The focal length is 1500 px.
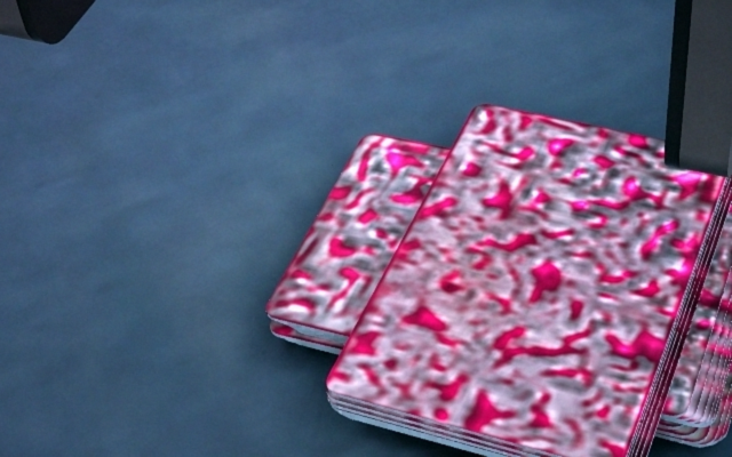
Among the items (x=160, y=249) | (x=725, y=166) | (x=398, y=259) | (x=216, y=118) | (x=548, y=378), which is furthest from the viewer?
(x=216, y=118)

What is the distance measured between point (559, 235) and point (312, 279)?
0.171 feet

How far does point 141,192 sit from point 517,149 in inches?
3.52

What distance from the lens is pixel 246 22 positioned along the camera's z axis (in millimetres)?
395

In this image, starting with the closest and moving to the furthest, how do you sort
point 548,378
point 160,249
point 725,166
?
1. point 725,166
2. point 548,378
3. point 160,249

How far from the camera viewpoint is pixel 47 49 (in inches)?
15.50

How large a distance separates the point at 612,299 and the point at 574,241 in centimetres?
1.7

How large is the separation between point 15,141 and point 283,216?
75mm

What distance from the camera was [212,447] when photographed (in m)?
0.298

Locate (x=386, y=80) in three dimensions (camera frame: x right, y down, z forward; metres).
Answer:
(0.005, -0.037, 0.373)

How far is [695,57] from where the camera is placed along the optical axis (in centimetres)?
14.5

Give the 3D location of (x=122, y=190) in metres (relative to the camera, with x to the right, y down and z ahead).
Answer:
(-0.057, -0.009, 0.353)

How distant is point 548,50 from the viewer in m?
0.376

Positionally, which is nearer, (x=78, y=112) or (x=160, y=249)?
(x=160, y=249)

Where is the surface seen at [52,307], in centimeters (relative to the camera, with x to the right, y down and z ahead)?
(-6.9, 1.7, 32.8)

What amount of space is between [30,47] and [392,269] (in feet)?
0.461

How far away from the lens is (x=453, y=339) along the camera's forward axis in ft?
0.958

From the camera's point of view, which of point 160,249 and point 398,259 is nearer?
point 398,259

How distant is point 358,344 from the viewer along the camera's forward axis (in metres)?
0.293

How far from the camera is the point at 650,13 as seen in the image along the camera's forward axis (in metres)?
0.383

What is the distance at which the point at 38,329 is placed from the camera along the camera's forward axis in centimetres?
32.4

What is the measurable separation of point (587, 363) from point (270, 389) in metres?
0.066

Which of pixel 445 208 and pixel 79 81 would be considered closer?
pixel 445 208
